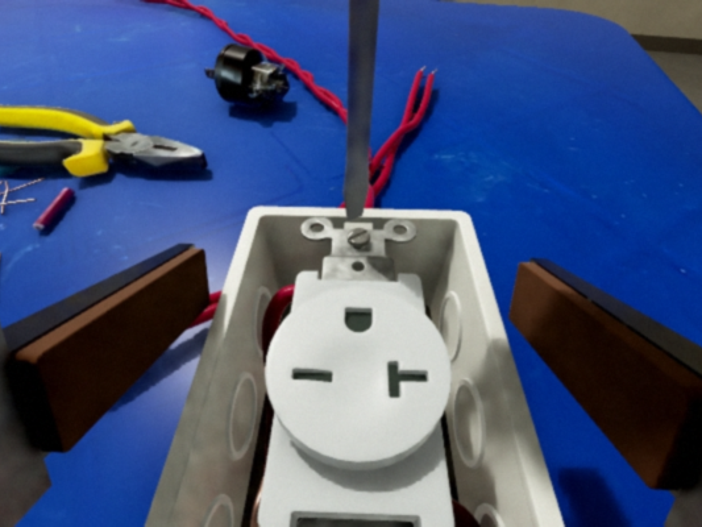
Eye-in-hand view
- Could you estimate how far the black plug at (253, 86) is from the camera (millimetres)? Format: JSON
- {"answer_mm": 234}
- In terms of distance to the camera, which is greater: the red twisted wires at (393, 146) or the white socket at (362, 345)? Format: JSON
- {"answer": "red twisted wires"}
- distance camera the surface at (178, 323)
[millimetres] Format: JSON
- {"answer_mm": 73}
- What's the depth of the surface at (544, 161) in this frame (millimetres)? Format: JSON
- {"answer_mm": 210}
- Compared with the surface at (592, 485), is the surface at (142, 236) farther from the camera? Format: JSON
- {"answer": true}
- please estimate depth for the surface at (266, 301)
[millimetres] Format: JSON
- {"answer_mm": 115}
- Checking: how far is the surface at (586, 434) from my camera right now (millimetres)? Format: JSON
- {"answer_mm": 110}
- Depth of the surface at (655, 515) from the viewer (millimetres)? Format: JSON
- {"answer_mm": 96}
